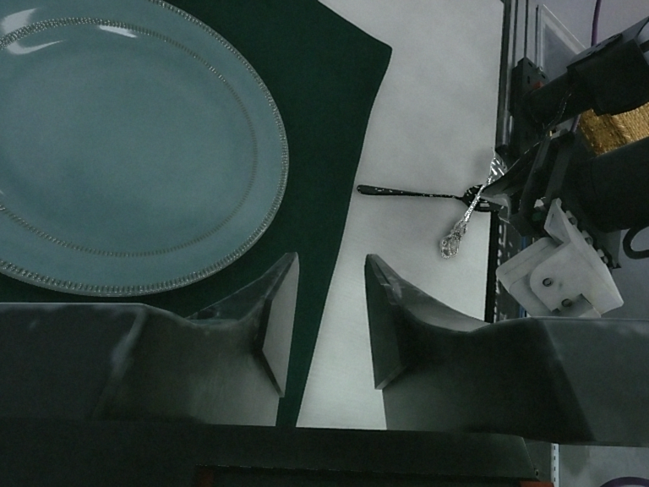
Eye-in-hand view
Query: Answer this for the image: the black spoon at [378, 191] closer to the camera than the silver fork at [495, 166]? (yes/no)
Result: Yes.
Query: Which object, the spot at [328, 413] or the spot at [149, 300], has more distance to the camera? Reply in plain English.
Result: The spot at [328, 413] is the farther one.
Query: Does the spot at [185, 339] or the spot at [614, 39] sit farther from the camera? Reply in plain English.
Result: The spot at [614, 39].
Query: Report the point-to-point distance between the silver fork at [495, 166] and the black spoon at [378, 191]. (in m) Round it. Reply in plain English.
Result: Best guess: 0.18m.
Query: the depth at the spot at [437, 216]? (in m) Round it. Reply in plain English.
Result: Approximately 0.37m.
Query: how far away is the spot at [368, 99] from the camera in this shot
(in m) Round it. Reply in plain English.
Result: About 0.34m from the camera.
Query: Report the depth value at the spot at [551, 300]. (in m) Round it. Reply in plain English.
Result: I'd estimate 0.19m.
